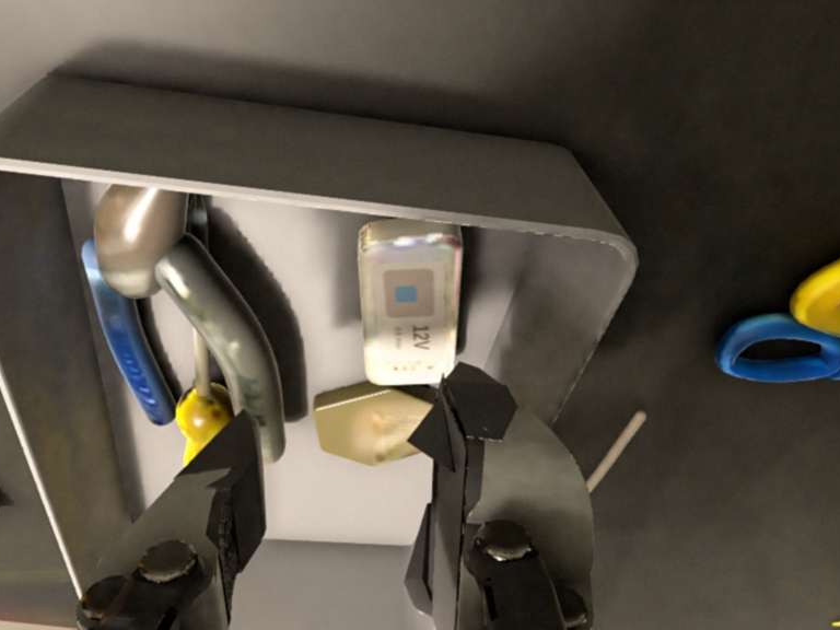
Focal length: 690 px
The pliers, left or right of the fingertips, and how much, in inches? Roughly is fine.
left by 2

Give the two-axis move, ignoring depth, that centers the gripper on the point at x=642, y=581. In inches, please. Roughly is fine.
right by 5 and down by 7

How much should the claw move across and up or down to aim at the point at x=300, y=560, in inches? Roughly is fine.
left by 1 and down by 5

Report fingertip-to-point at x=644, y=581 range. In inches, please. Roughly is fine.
10

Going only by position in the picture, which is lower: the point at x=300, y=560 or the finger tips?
the point at x=300, y=560

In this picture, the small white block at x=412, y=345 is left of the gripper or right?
right

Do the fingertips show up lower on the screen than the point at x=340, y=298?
yes

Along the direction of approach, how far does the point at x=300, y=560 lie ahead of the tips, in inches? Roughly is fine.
3

